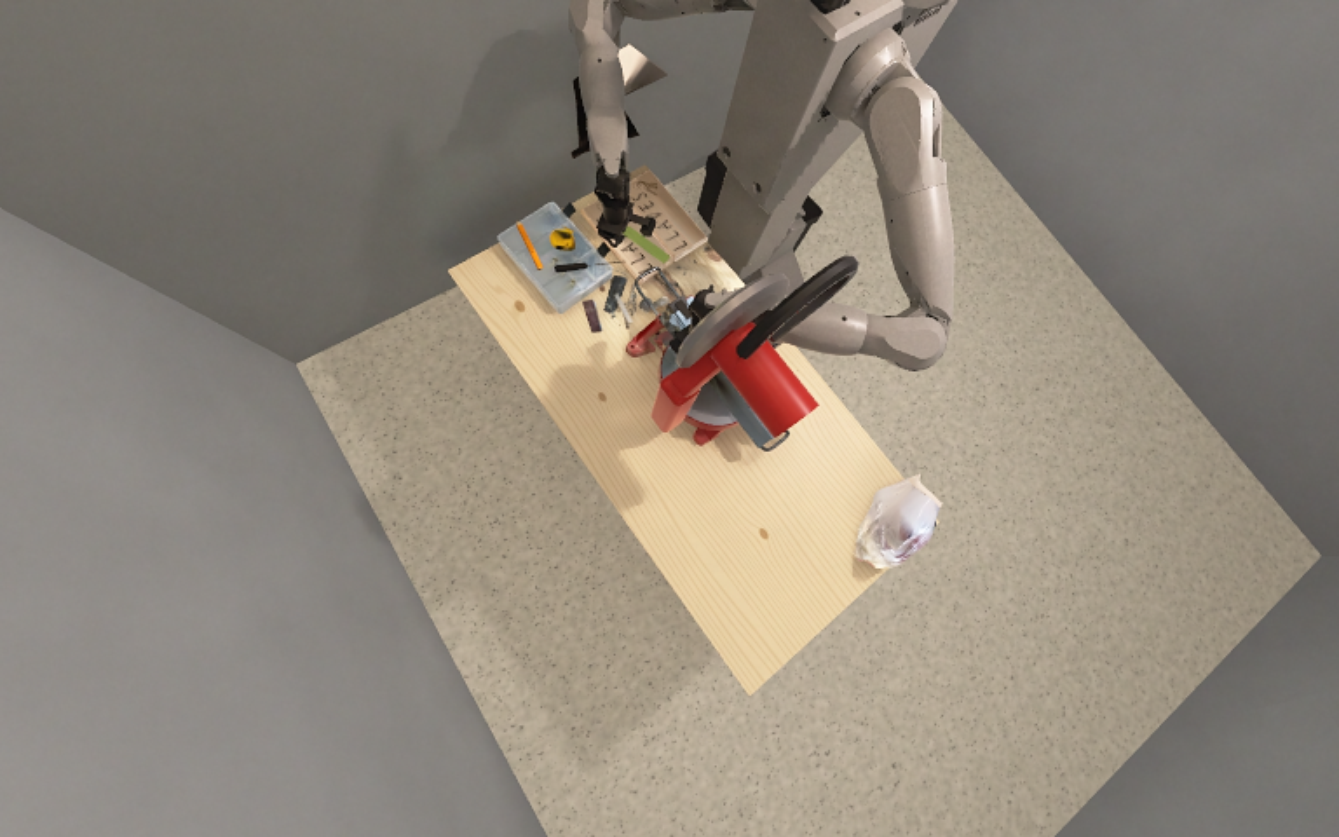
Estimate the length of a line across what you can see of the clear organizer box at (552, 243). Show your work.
True size ≈ 29.0 cm
Opposite edges: (528, 215), (592, 291)
Size in the image = √((592 - 528)² + (291 - 215)²) = 99 px
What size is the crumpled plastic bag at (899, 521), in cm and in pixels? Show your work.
True size ≈ 25.4 cm
Opposite edges: (878, 568), (918, 481)
Size in the image = √((918 - 878)² + (568 - 481)²) = 96 px
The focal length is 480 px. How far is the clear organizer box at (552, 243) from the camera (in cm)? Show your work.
Distance from the camera = focal length · true size / size in the image = 480 · 29.0 / 99 = 140.6 cm
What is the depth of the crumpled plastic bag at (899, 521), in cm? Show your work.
Distance from the camera = focal length · true size / size in the image = 480 · 25.4 / 96 = 127.0 cm
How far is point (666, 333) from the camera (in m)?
1.351
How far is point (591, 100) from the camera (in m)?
1.097
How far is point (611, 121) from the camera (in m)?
1.081
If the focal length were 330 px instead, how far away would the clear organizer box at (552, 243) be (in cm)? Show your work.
Distance from the camera = focal length · true size / size in the image = 330 · 29.0 / 99 = 96.7 cm
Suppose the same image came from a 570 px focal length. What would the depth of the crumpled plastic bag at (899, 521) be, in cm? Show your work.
Distance from the camera = focal length · true size / size in the image = 570 · 25.4 / 96 = 150.8 cm
